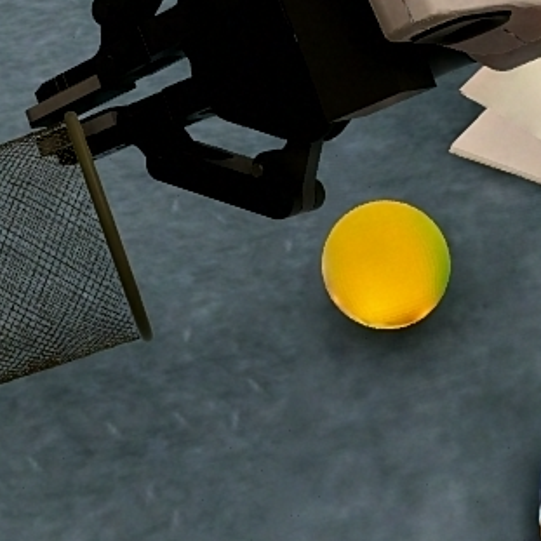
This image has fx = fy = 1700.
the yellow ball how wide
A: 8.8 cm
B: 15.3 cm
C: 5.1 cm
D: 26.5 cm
C
